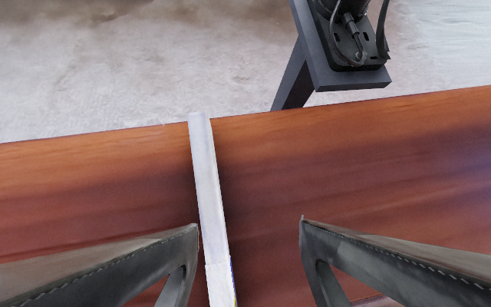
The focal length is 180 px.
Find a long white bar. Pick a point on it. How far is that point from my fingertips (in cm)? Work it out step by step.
Where the fingertips would meet: at (249, 234), depth ≈ 8.1 cm
Long white bar: at (215, 255), depth ≈ 12.6 cm
Forward = object depth - fingertip depth = 12.6 - 8.1 = 4.5 cm
Right of the fingertips ≈ -2.2 cm
Down from the fingertips ≈ 3.4 cm
Distance = √(forward² + right² + down²) = √(4.5² + (-2.2)² + 3.4²) = 6.1 cm
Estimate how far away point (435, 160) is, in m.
0.187
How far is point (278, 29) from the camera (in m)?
1.481
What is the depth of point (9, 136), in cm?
103.8
